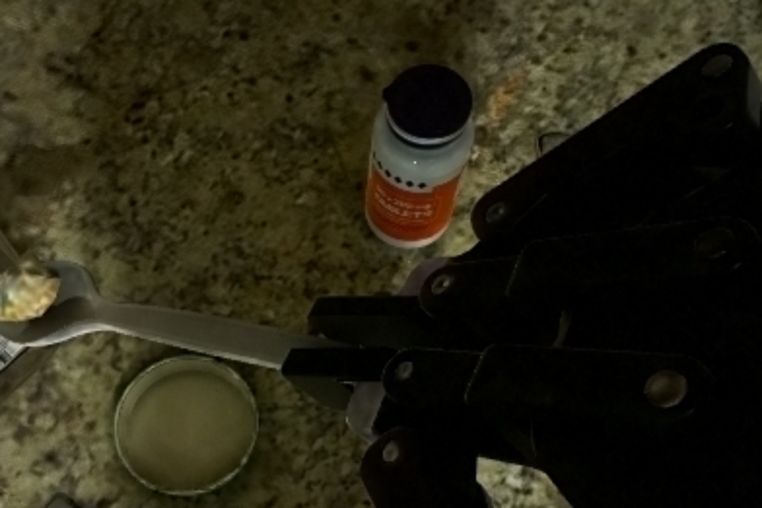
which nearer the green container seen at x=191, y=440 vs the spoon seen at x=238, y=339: spoon
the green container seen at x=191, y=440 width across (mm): 74
